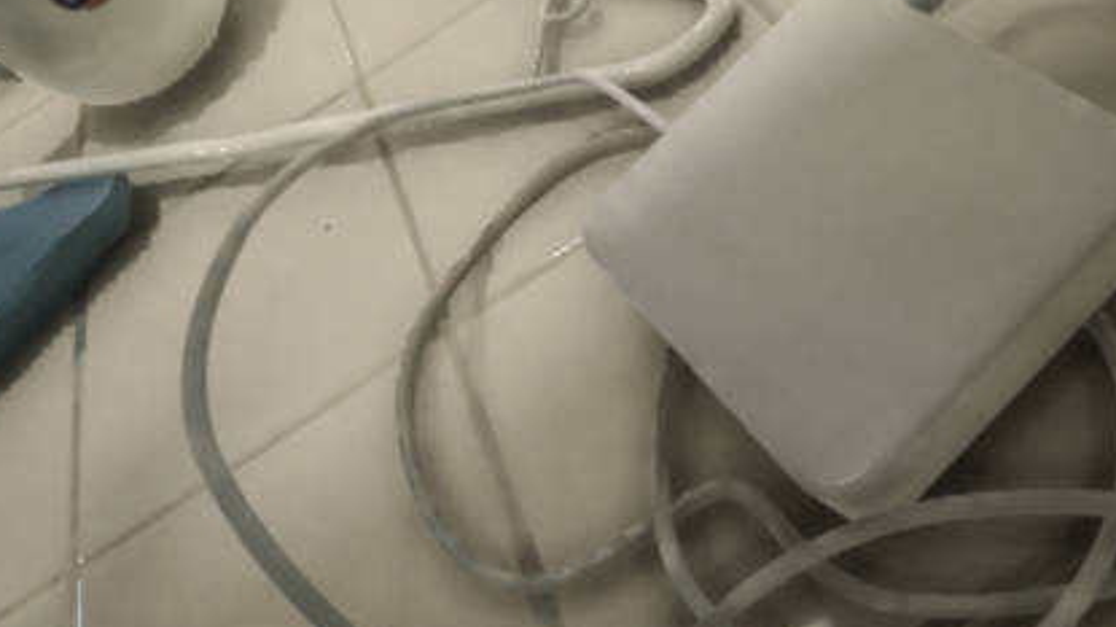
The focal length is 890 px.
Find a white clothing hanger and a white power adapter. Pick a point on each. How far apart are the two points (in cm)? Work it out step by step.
White clothing hanger: pixel (708, 30), depth ≈ 22.9 cm
White power adapter: pixel (867, 286), depth ≈ 14.8 cm
Gap in the image plane ≈ 6.2 cm
Depth gap = 22.9 − 14.8 = 8.1 cm
Distance = √(gap in the image plane² + depth gap²) = √(6.2² + 8.1²) = 10.2 cm
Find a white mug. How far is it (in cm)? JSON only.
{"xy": [71, 4], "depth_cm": 28.4}
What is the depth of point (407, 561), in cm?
18.7
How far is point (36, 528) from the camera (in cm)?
23.3
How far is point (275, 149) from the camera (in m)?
0.266
